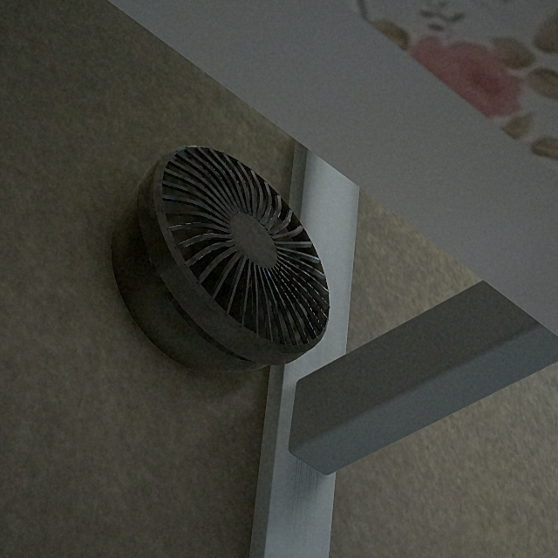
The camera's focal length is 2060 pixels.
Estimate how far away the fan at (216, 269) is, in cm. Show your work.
Actual size: about 19.8 cm
Edge pixels: (148, 168), (280, 365)
Apparent size = sqrt((280 - 148)^2 + (365 - 168)^2) = 237 px
Depth = focal length * actual size / apparent size = 2060 * 19.8 / 237 = 172.1 cm
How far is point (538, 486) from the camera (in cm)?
206.7
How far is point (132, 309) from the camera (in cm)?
173.4
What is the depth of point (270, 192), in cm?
184.4
